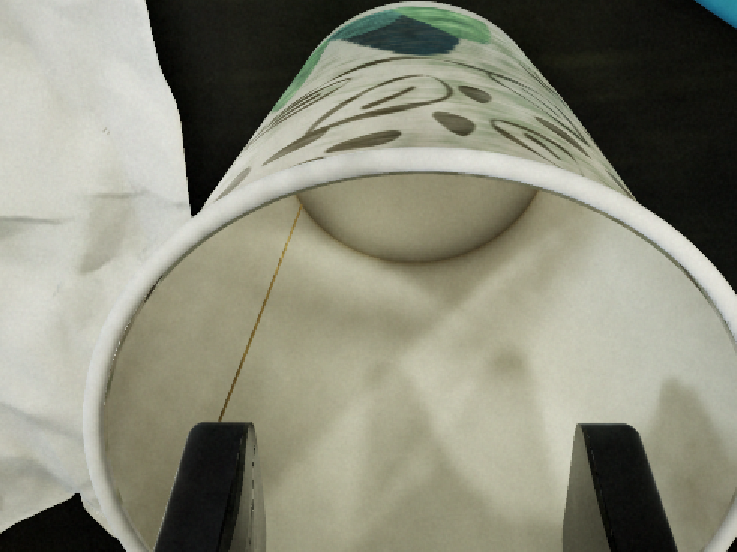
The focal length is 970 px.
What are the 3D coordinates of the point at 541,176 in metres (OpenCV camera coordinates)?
(0.019, -0.011, 0.104)

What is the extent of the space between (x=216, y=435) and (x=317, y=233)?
0.396ft

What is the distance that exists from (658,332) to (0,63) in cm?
14.7

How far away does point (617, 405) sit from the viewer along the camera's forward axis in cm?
16.5

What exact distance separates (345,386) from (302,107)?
6.8 centimetres

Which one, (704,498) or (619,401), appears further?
(619,401)

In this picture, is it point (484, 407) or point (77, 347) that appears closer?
point (484, 407)

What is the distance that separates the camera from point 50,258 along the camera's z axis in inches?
9.00

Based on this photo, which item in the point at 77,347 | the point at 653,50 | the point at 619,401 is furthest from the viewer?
the point at 77,347

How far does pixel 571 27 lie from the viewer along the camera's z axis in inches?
8.31

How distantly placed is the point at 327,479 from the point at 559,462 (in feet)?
0.135

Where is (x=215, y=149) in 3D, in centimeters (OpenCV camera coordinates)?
(-3.6, -3.0, 22.8)

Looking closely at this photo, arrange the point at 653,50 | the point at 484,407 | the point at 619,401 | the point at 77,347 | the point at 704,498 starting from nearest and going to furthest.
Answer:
the point at 704,498, the point at 619,401, the point at 484,407, the point at 653,50, the point at 77,347

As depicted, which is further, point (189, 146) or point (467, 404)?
point (189, 146)

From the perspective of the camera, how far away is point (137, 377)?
136mm

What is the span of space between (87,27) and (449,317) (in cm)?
9.7

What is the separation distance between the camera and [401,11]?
19.9 centimetres

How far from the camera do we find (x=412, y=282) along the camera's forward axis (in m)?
0.226

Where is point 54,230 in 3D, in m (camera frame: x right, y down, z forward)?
(-0.072, -0.010, 0.225)

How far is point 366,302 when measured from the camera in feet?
0.713

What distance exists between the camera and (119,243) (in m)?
0.228

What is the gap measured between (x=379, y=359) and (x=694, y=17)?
3.96 inches

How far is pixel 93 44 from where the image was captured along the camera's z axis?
0.665ft
